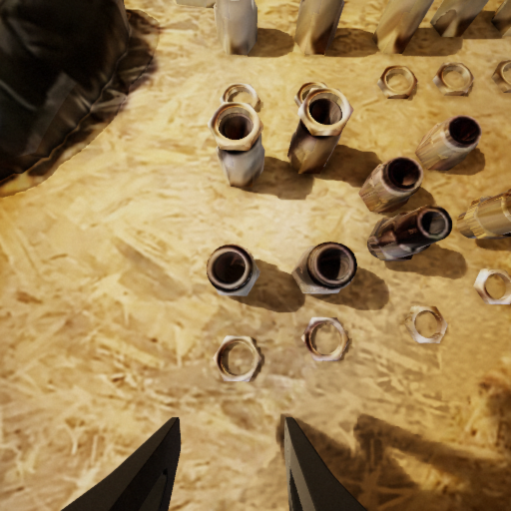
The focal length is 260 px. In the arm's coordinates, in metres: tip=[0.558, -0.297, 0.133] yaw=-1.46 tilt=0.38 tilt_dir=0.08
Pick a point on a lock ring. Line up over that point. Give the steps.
Lock ring: at (224, 372)
Going straight down, the gripper lands at: (240, 382)
Error right in the image ≈ -0.009 m
Error up in the image ≈ 0.007 m
Image right, in the arm's axes = (cos(yaw), sin(yaw)) = (cos(-1.46), sin(-1.46)) = (0.111, -0.994)
Image up, in the arm's axes = (-sin(yaw), cos(yaw)) = (0.994, 0.111)
Move = error right × image right + error up × image up = -0.009 × (0.111, -0.994) + 0.007 × (0.994, 0.111) = (0.006, 0.010) m
Goal = tip + move = (0.558, -0.297) + (0.006, 0.010) = (0.564, -0.287) m
Length of the move = √(0.006² + 0.010²) = 0.012 m
Lined up already (within 0.02 m)? 0.012 < 0.02, so yes
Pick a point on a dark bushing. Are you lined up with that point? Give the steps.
Dark bushing: at (400, 231)
Going straight down, the gripper lands at: (240, 382)
Error right in the image ≈ 0.083 m
Error up in the image ≈ 0.084 m
Image right, in the arm's axes = (cos(yaw), sin(yaw)) = (cos(-1.46), sin(-1.46)) = (0.111, -0.994)
Image up, in the arm's axes = (-sin(yaw), cos(yaw)) = (0.994, 0.111)
Move = error right × image right + error up × image up = 0.083 × (0.111, -0.994) + 0.084 × (0.994, 0.111) = (0.093, -0.073) m
Goal = tip + move = (0.558, -0.297) + (0.093, -0.073) = (0.651, -0.370) m
Length of the move = √(0.093² + (-0.073)²) = 0.118 m
Lined up (within 0.02 m)? 0.118 ≥ 0.02, so no
